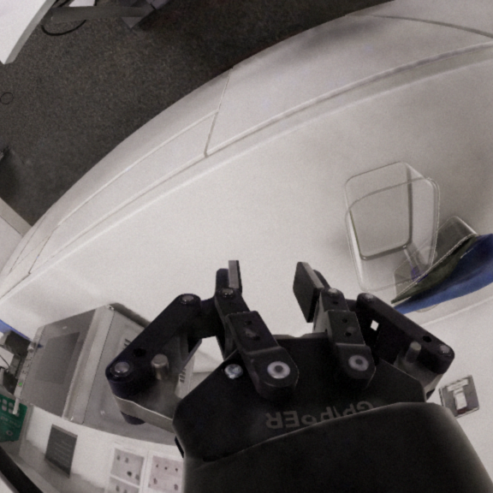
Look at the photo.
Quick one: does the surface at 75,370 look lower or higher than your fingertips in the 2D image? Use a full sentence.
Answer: In the 2D image, the surface at 75,370 appears lower than the fingertips.
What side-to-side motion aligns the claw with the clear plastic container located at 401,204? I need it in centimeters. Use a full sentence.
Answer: The arm's lateral step to align the jaws with the clear plastic container located at 401,204 is 19.4 centimeters to the right.
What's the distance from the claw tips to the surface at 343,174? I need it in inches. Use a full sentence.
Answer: From the end effector fingertips to the surface at 343,174 it is 6.6 inches.
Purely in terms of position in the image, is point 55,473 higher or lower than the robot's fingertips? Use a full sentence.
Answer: Point 55,473 is lower in the image.
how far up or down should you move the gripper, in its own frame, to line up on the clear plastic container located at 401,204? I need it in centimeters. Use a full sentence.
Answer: In the gripper's frame, the vertical correction needed to align with the clear plastic container located at 401,204 is 2.8 centimeters up.
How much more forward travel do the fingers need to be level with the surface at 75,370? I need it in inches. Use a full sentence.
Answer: In the pointing direction, the distance still to close between the jaws and the surface at 75,370 is 5.8 inches.
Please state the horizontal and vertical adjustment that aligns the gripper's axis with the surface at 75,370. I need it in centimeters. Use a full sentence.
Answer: The sideways and vertical offset from the gripper's axis to the surface at 75,370 is 29.7 centimeters to the left and 28.2 centimeters down.
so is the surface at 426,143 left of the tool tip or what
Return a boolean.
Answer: false
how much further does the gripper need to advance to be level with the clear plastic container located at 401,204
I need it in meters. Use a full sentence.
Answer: Depth-wise, along the approach, the clear plastic container located at 401,204 lies in front of the fingers by 0.125 meters.
